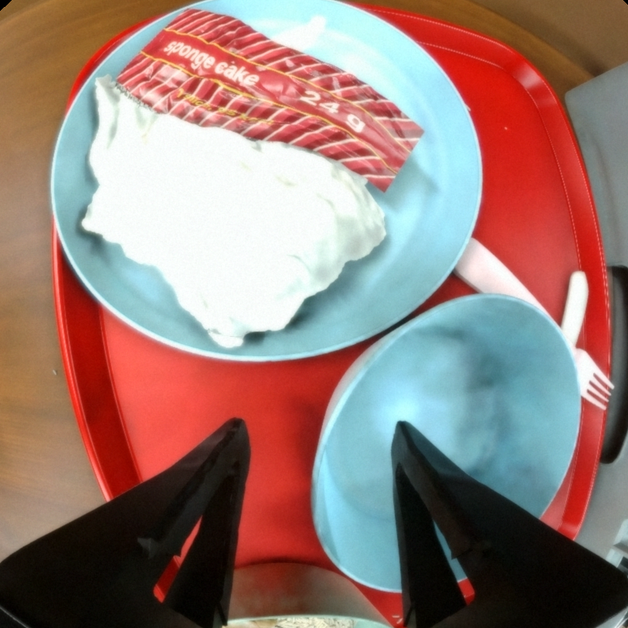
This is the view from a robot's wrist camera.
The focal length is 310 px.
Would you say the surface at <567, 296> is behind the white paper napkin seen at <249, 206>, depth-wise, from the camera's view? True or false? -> true
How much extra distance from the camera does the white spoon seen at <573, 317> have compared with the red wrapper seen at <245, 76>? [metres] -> 0.053 m
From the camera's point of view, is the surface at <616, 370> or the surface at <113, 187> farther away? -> the surface at <616, 370>
